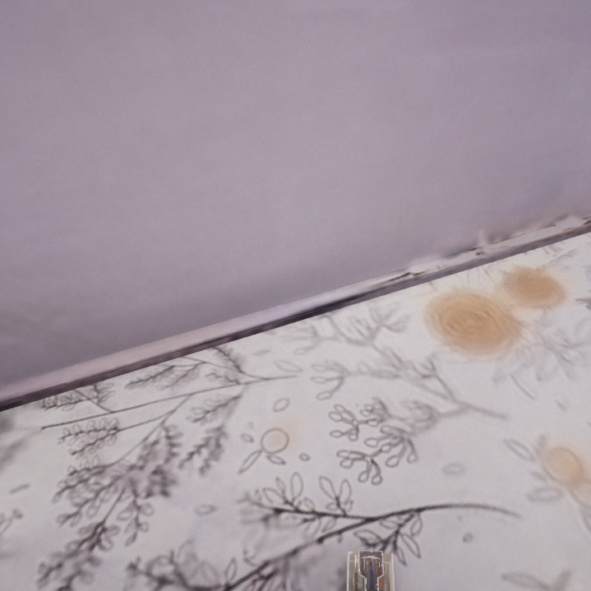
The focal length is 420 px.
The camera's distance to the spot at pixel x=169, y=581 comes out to 11.9 cm.
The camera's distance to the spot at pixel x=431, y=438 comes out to 14.1 cm.
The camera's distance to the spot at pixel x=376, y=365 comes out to 16.5 cm.
